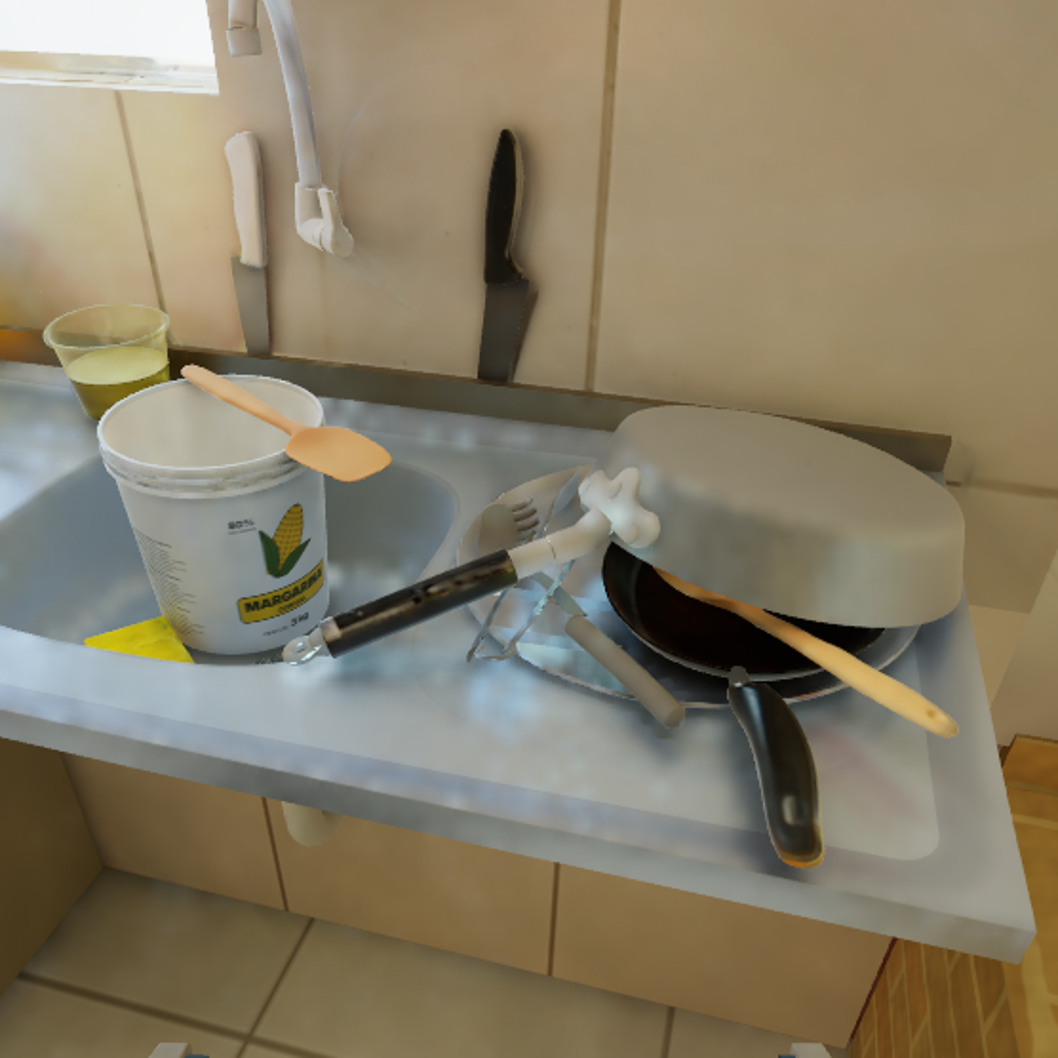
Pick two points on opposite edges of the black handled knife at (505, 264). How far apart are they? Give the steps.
Actual span: about 21.9 cm
Opposite edges: (500, 380), (512, 131)
Span in pixels = sqrt((512 - 500)^2 + (380 - 131)^2) = 249 px
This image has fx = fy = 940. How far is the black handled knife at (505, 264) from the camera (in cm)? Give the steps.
Depth = focal length * actual span / span in pixels = 940 * 21.9 / 249 = 82.7 cm
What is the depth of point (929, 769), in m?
0.56
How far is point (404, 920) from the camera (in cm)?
153.2
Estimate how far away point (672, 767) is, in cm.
56.6
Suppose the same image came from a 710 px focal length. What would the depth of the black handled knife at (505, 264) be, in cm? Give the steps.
Depth = focal length * actual span / span in pixels = 710 * 21.9 / 249 = 62.4 cm
